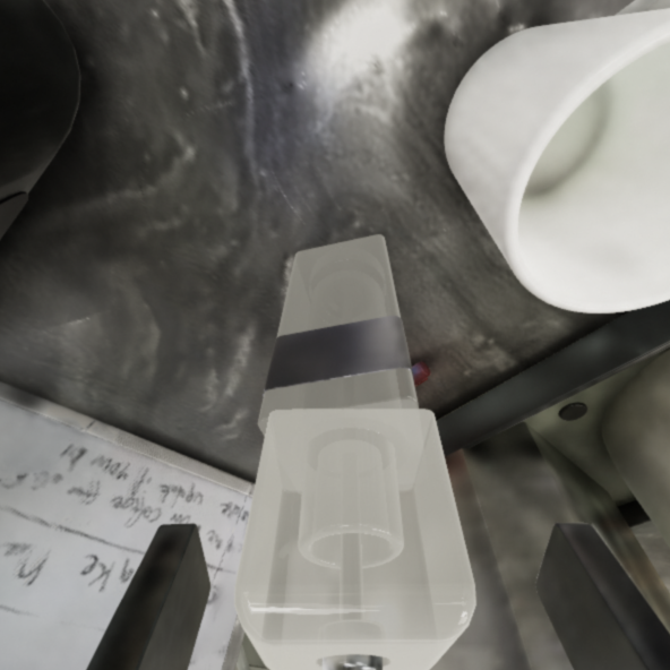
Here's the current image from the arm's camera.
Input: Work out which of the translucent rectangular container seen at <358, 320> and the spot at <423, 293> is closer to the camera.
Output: The translucent rectangular container seen at <358, 320>
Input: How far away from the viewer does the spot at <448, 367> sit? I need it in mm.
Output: Approximately 240 millimetres
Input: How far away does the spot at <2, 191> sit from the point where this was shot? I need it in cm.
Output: Approximately 11.6 centimetres
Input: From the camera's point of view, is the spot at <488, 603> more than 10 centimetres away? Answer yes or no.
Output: Yes
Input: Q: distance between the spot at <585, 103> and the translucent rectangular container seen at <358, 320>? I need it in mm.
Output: Approximately 122 millimetres
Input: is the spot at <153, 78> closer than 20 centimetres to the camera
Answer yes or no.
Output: Yes
